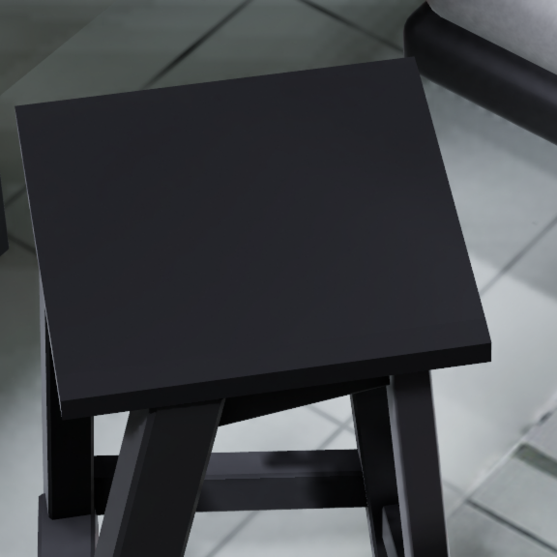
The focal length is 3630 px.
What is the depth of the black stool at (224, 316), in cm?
233.2
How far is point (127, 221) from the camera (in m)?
2.397
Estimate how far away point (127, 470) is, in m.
2.366
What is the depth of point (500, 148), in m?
3.254
